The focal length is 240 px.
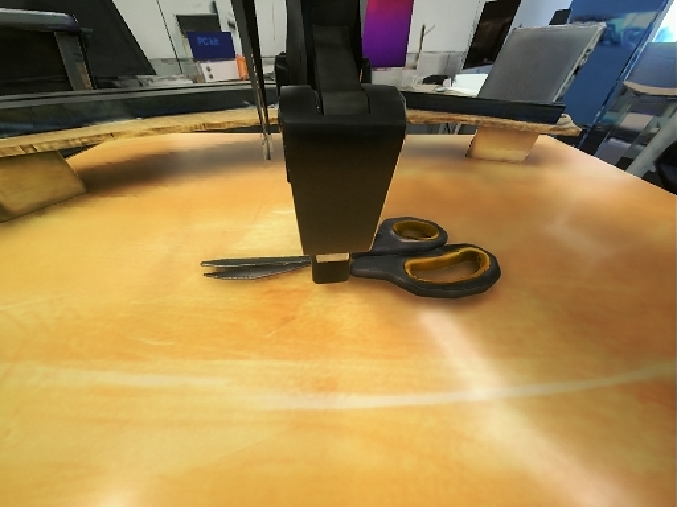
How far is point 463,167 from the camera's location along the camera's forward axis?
12.05 inches

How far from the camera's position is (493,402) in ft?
0.358

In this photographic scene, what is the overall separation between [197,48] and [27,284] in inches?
65.51

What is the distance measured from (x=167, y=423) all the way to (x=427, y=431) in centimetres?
10.9

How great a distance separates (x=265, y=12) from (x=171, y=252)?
194.4cm

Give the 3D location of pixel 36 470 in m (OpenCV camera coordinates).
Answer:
(-0.113, 0.081, 0.091)

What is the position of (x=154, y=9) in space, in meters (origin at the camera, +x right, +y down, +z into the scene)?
(-0.942, -1.246, 1.237)

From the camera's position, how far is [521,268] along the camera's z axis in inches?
6.77

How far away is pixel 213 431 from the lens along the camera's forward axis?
10.0cm

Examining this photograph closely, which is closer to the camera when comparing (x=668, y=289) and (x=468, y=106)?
(x=668, y=289)

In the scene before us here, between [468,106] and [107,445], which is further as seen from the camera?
[468,106]

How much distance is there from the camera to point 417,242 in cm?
17.7

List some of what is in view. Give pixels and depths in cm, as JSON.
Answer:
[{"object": "black handled scissors", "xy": [381, 264], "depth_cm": 15.9}, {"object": "black curved track", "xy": [197, 102], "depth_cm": 26.1}]

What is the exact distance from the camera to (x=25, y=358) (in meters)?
0.122

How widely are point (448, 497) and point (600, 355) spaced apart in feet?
0.359

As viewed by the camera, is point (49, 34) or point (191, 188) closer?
point (191, 188)

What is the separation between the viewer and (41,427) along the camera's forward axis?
101 mm

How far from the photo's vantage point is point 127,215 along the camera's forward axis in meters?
0.218
